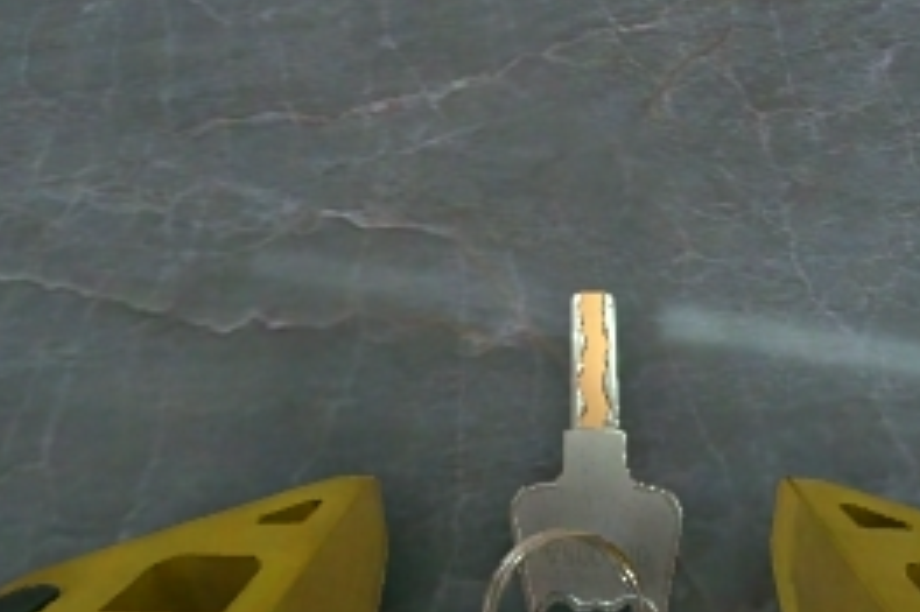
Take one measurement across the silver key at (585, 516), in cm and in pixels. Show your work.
True size: about 2.3 cm
Edges: (513, 496), (678, 542)
Size in pixels = sqrt((678 - 513)^2 + (542 - 496)^2) = 171 px
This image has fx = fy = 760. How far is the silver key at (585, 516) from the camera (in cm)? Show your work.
Depth = focal length * true size / size in pixels = 760 * 2.3 / 171 = 10.2 cm
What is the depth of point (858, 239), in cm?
12.8
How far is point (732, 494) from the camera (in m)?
0.11
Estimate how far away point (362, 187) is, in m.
0.14
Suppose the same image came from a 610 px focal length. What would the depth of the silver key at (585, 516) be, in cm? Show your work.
Depth = focal length * true size / size in pixels = 610 * 2.3 / 171 = 8.2 cm
